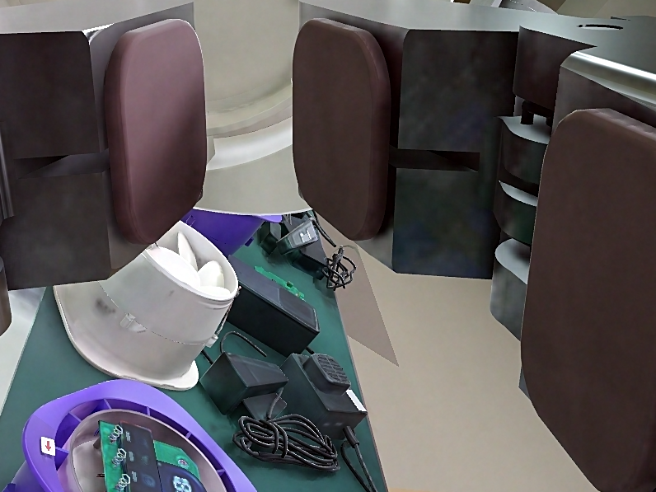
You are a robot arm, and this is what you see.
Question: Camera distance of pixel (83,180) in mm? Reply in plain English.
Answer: It's roughly 104 mm from the lens.

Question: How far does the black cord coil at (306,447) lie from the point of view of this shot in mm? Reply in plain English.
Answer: Roughly 762 mm.

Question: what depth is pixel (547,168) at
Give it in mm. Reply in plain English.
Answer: Somewhere near 73 mm.

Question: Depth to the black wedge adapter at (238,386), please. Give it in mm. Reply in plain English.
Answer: Depth: 734 mm.

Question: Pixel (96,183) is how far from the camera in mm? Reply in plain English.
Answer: Approximately 105 mm.

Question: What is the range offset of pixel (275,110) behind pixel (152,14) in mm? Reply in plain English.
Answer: It's 88 mm farther away.

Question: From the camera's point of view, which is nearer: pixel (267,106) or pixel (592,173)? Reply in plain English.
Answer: Pixel (592,173), by the look of it.

